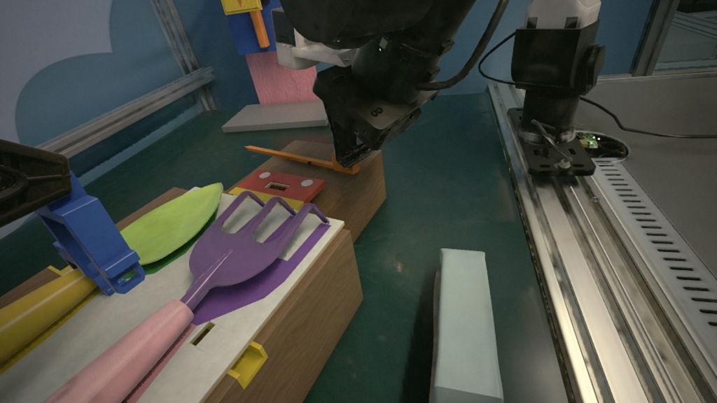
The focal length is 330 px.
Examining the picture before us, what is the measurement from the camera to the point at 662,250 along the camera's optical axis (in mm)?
305

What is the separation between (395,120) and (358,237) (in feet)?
0.556

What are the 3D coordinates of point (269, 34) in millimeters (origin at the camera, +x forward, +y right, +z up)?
(643, -173, 327)

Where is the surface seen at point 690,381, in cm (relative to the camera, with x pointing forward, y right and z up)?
(21.8, 22.0, -12.0)

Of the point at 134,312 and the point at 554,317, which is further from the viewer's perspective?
the point at 554,317

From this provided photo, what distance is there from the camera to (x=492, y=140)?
20.39 inches

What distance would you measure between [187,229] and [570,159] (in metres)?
0.391

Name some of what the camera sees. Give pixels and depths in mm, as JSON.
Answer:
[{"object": "toy fork", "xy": [215, 266], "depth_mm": 208}, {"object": "orange stick", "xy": [253, 148], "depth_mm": 437}, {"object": "green toy trowel", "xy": [152, 243], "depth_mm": 264}, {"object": "clip", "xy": [100, 243], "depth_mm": 132}]

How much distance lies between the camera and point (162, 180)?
56.2 cm

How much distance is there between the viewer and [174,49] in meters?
0.800

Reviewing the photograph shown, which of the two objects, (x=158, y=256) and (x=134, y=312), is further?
(x=158, y=256)

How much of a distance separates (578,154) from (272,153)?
0.382 m

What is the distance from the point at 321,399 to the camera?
9.37 inches

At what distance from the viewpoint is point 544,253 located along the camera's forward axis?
322 mm

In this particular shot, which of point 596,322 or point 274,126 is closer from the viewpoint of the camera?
point 596,322

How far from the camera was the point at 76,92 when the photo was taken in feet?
1.951

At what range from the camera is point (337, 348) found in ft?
0.880

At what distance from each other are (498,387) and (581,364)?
0.108 metres
